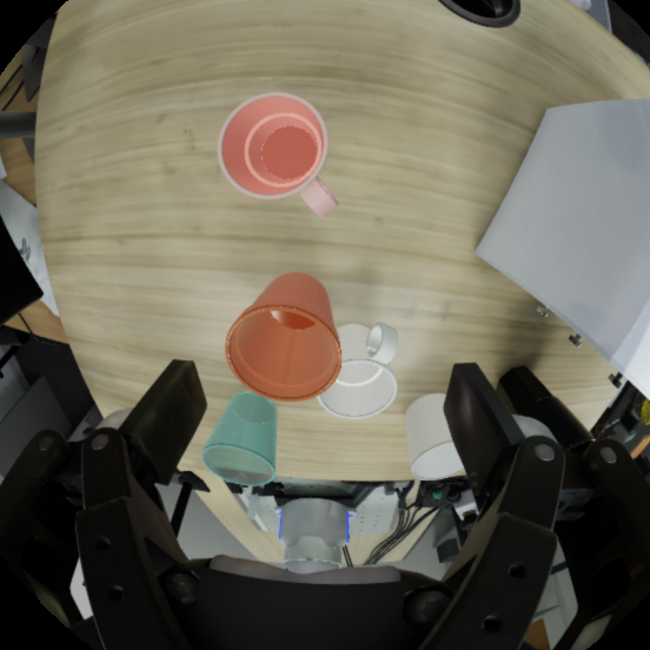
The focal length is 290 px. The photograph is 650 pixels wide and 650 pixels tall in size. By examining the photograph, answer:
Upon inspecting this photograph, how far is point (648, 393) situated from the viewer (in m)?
0.096

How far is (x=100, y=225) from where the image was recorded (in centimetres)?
21.4

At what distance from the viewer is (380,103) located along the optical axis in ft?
0.542

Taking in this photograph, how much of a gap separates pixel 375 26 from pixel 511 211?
0.606 feet

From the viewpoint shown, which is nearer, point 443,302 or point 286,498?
point 443,302

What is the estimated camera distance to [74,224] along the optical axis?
211 millimetres

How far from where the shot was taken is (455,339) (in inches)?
10.49

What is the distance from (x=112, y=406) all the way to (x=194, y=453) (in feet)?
0.493

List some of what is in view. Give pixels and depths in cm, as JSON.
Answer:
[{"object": "pink mug", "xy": [283, 152], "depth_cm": 18.6}, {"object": "orange cup", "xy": [293, 309], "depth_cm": 16.0}]

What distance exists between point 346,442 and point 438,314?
0.666 ft

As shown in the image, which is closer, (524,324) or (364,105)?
(364,105)

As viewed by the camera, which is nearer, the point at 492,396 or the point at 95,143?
the point at 492,396

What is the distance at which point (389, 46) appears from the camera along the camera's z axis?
0.455 feet

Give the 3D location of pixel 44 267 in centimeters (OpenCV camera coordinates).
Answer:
(-55.1, -10.2, 36.0)

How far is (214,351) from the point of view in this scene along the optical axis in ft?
0.925

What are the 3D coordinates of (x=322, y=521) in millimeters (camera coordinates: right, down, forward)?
(-11, 400, 491)

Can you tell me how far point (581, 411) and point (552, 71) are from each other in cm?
50.0

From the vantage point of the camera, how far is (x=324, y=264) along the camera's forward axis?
0.233m
